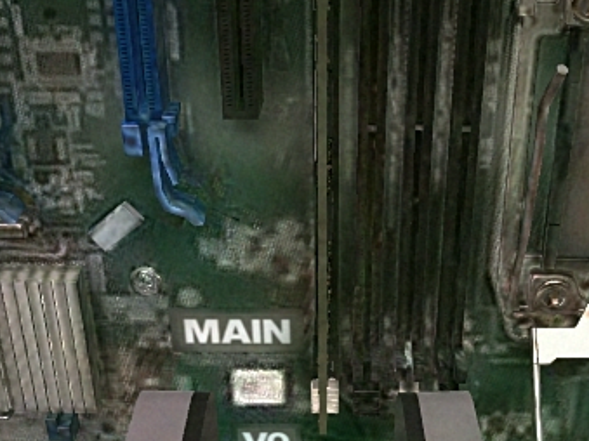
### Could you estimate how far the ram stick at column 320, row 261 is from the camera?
About 19.5 cm.

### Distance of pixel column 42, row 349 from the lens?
About 23.9 cm.

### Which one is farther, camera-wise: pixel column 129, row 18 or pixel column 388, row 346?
Pixel column 388, row 346.

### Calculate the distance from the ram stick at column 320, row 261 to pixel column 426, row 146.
About 3.8 cm.

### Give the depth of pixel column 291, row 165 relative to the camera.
About 22.2 cm.

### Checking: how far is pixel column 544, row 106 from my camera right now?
About 16.3 cm.

